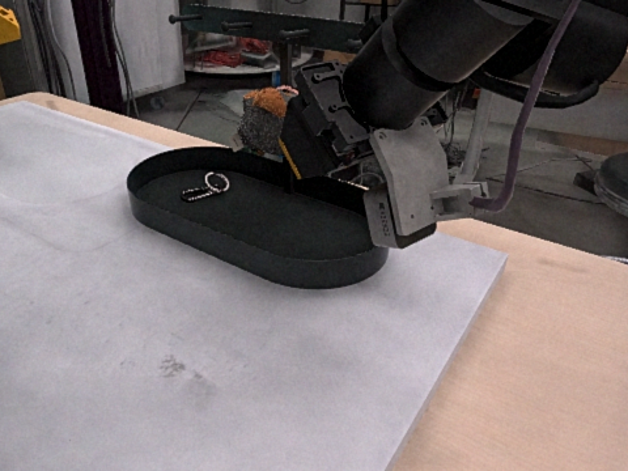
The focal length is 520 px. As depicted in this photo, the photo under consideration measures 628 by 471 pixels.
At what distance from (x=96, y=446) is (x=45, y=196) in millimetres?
352

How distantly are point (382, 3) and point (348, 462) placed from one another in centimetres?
27.5

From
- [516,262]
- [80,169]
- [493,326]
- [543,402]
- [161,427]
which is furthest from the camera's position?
[80,169]

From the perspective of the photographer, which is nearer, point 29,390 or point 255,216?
point 29,390

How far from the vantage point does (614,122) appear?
1.729m

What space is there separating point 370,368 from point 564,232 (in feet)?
5.427

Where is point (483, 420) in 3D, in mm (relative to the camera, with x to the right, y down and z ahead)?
(116, 128, 367)

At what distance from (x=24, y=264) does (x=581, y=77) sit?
457 millimetres

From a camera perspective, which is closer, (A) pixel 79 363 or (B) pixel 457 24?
(B) pixel 457 24

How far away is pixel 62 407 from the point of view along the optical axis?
32.7 centimetres

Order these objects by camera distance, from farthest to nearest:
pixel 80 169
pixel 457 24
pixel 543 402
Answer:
pixel 80 169 > pixel 543 402 > pixel 457 24

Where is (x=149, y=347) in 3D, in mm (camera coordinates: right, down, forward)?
(-122, 83, 377)

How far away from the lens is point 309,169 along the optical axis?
37.3cm

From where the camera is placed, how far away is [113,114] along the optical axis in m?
0.854

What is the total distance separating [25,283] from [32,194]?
175 millimetres

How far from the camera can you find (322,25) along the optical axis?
0.449m

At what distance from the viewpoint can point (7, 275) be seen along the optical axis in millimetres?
439

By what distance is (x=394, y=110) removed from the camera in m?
0.321

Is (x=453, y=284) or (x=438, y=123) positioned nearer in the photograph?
(x=438, y=123)

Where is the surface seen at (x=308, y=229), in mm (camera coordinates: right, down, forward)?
(-6, -6, 521)

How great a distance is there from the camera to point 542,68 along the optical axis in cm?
23.9

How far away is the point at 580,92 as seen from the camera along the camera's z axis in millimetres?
314

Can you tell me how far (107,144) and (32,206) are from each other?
17.8 centimetres
